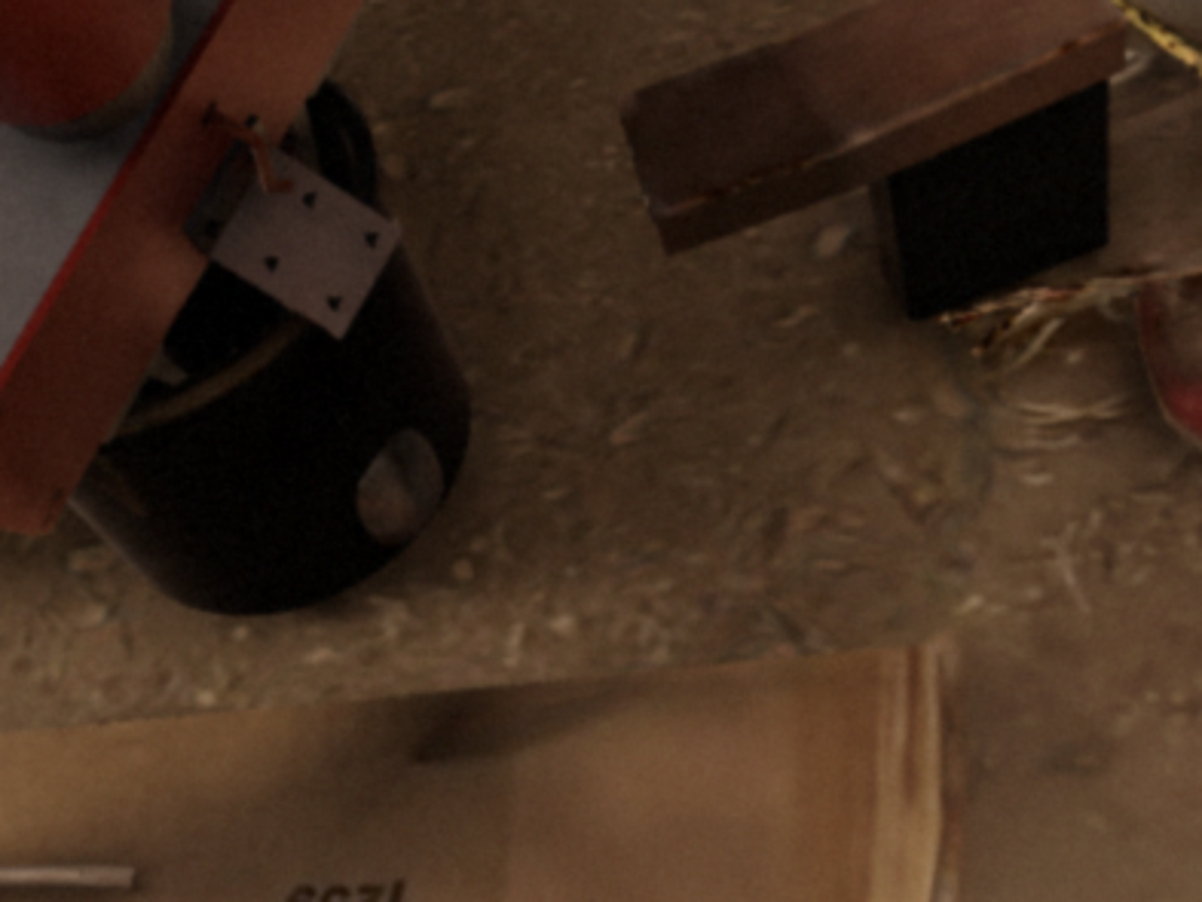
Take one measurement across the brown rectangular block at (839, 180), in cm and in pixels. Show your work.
Real size ≈ 12.1 cm
Edges: (664, 251), (1125, 65)
Size in pixels = sqrt((1125 - 664)^2 + (251 - 65)^2) = 497 px
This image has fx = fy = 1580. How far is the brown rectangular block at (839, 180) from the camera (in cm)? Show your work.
Depth = focal length * real size / size in pixels = 1580 * 12.1 / 497 = 38.5 cm
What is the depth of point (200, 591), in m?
0.45
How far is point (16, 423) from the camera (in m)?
0.28
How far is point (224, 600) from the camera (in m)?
0.45
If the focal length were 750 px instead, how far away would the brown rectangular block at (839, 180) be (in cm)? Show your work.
Depth = focal length * real size / size in pixels = 750 * 12.1 / 497 = 18.3 cm
